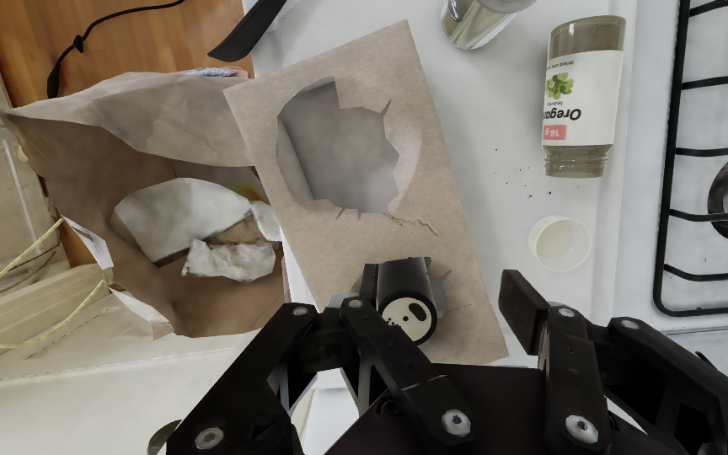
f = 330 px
I want to know how far the stove grate @ (682, 31) is from the camera. In mm, please.
=> 256
With the spice jar @ (582, 125) as zero, what's the depth of the crumpled tissue @ (254, 264)? In mm, please.
=> 339
What's the depth to the surface at (50, 333)? In mm, please.
=> 339
How far is the white paper @ (172, 208) from where the picture was taken? In mm, please.
=> 472
